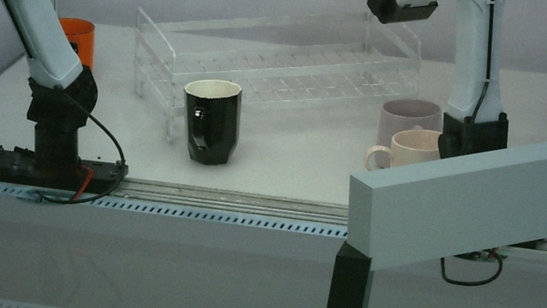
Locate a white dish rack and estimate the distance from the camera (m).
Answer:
[333, 17], 3.723 m

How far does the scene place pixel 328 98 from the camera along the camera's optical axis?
3.48 metres

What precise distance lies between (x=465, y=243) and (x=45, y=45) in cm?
99.5

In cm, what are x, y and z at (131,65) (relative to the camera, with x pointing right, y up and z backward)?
(-23.7, 14.8, -379.3)

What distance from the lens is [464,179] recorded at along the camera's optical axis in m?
2.31

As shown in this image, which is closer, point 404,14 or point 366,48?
point 404,14

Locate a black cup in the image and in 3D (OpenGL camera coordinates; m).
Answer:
(221, 109), at (-0.076, 0.065, -3.306)

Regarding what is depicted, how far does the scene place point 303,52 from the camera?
3726 millimetres

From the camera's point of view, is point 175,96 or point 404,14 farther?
point 175,96

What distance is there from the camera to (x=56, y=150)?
322.7cm

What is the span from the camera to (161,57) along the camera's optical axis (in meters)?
3.66

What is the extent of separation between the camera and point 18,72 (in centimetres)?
374.1

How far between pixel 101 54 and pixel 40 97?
24.51 inches

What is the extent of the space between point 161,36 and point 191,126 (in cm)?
19.7

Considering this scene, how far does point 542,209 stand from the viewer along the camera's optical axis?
7.780 ft

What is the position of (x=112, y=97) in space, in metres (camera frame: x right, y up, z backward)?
(-0.257, 0.091, -3.635)

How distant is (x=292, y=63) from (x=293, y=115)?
26.7 centimetres

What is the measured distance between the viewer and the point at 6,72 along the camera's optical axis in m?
3.74
